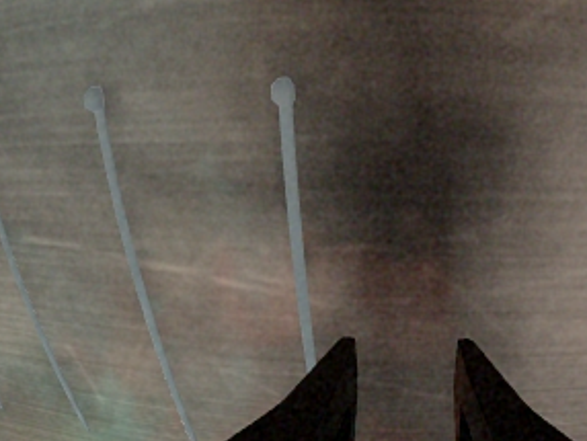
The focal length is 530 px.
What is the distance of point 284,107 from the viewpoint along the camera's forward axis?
10.1 centimetres

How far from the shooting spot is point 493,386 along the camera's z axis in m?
0.079

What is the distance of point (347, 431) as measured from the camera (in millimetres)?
99

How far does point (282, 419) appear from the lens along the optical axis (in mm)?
73

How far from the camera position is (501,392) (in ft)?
0.250

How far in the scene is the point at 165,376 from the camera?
0.478 ft
